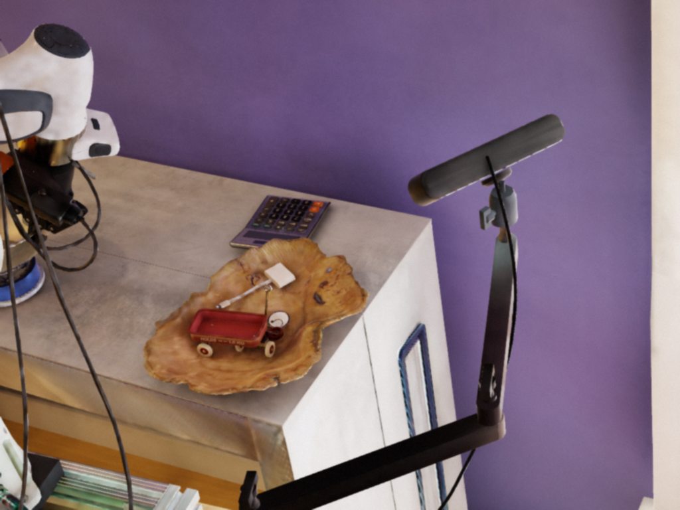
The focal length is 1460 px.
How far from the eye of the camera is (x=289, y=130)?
2171mm

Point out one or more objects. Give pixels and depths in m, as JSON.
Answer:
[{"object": "red toy wagon", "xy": [245, 327], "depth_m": 1.902}, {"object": "white adapter cable", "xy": [275, 272], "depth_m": 1.985}]

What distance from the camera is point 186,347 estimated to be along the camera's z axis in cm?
191.1

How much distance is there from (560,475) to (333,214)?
0.610 meters

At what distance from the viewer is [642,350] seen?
83.91 inches

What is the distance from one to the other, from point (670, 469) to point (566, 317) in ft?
0.979

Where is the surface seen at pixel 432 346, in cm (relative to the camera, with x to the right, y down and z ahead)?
(14.0, 13.9, 219.9)

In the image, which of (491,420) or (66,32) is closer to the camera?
(491,420)

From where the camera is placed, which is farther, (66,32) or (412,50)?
(412,50)

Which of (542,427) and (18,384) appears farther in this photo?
(542,427)

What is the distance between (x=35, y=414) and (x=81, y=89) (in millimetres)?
1307

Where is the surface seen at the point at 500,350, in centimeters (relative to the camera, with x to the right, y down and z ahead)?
(14.7, 8.8, 133.1)

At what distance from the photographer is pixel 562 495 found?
2411mm

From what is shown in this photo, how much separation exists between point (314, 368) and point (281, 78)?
1.537 feet

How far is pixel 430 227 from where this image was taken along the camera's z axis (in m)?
2.104

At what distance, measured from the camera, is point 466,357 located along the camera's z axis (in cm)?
230.7

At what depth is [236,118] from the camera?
2204mm

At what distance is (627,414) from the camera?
2.226m
